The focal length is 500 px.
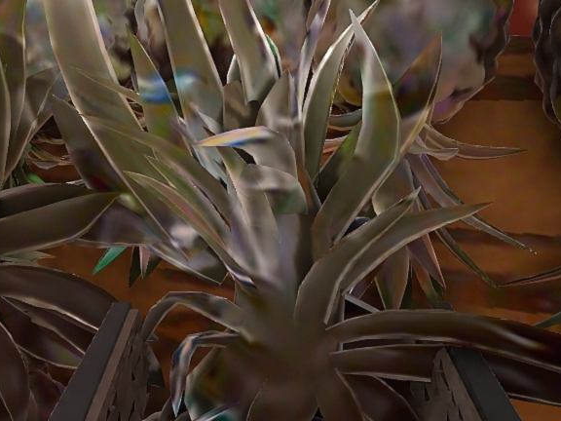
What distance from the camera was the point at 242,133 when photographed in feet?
0.289

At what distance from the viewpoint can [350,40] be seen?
4.97 inches

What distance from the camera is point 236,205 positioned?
111 mm

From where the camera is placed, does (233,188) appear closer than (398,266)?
Yes

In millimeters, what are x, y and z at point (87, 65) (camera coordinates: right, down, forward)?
(-53, -40, 136)

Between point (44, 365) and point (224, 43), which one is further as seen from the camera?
point (224, 43)

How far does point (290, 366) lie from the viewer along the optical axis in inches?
4.20

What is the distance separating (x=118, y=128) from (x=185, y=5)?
1.39 inches

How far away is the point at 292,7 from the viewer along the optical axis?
0.743ft

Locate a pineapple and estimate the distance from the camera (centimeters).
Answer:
(259, 150), 9.6 centimeters

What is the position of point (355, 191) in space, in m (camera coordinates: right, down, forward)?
(0.016, -0.004, 0.106)

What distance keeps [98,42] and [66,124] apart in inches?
1.65

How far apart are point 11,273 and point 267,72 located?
9.3cm

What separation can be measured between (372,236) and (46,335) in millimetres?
121

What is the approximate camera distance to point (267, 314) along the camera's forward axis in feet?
0.351

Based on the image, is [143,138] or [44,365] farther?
[44,365]

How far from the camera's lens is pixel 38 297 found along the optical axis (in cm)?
14.3

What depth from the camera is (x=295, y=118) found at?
0.112 m
